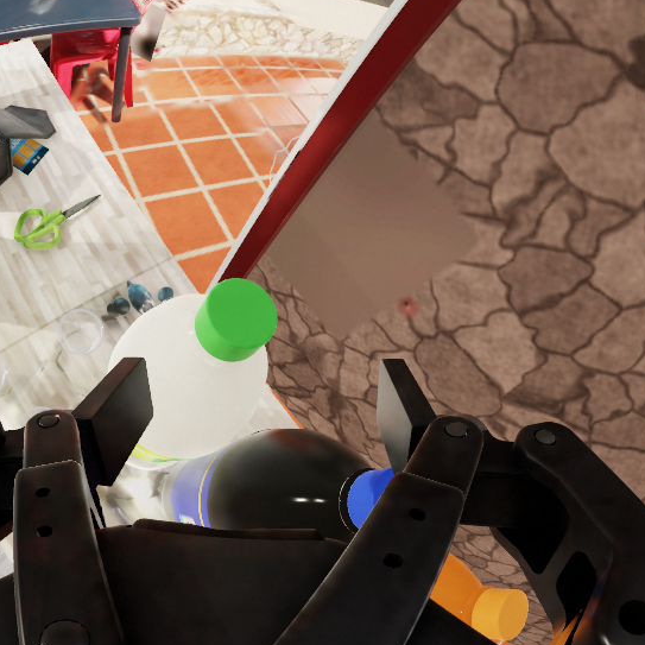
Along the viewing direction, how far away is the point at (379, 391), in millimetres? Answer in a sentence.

From the lens, the point at (379, 391) is about 121 millimetres away.

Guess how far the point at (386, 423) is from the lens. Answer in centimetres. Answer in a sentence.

Looking through the camera, the point at (386, 423) is about 11.1 centimetres away.

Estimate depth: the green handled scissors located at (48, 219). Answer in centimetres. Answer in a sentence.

The distance between the lens and the green handled scissors located at (48, 219) is 42.7 centimetres.

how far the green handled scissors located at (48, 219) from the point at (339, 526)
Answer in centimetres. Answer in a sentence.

The vector from the green handled scissors located at (48, 219) to the point at (339, 526) has a length of 49.4 centimetres.

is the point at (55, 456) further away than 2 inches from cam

Yes.

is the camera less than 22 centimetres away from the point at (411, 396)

Yes.

